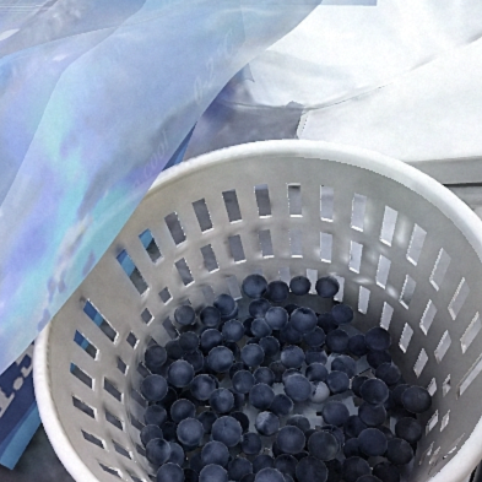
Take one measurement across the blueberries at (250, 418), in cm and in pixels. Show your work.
Actual size ≈ 14.0 cm
Edges: (147, 409), (421, 434)
Size in pixels = √((421 − 147)² + (434 − 409)²) = 275 px
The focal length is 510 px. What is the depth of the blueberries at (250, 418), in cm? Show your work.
Depth = focal length × actual size ÷ size in pixels = 510 × 14.0 ÷ 275 = 26.0 cm
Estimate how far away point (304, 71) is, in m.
0.423
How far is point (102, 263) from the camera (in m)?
0.247
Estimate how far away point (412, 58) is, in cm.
39.8
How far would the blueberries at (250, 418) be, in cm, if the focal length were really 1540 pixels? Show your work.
Depth = focal length × actual size ÷ size in pixels = 1540 × 14.0 ÷ 275 = 78.4 cm
